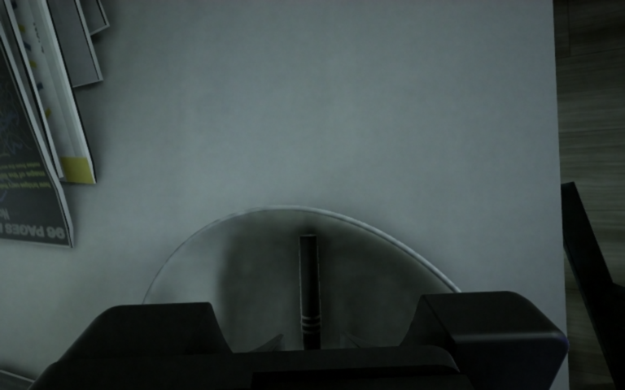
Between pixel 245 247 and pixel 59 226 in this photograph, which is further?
pixel 59 226

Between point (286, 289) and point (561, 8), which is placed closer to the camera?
point (286, 289)

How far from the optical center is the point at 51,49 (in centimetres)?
21.7

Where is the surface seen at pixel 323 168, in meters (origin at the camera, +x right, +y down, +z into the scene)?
(0.007, -0.017, 0.173)

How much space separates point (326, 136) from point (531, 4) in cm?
12.2

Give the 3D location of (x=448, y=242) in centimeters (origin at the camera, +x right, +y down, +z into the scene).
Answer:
(7.3, 2.5, 14.6)

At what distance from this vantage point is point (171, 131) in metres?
0.220

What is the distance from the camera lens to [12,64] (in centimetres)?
21.9

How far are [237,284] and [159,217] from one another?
9.8 centimetres

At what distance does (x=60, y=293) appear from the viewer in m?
0.263

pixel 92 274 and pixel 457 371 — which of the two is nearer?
pixel 457 371

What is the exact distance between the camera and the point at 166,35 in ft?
0.742

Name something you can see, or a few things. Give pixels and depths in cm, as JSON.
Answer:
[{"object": "dark magazine", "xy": [31, 93], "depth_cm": 22.9}]

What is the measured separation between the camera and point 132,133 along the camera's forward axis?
23.6 centimetres

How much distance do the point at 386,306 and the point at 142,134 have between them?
0.762 ft

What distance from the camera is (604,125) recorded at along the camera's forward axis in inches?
30.84

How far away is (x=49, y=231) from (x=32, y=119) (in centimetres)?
10.8

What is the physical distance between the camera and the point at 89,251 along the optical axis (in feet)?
0.821
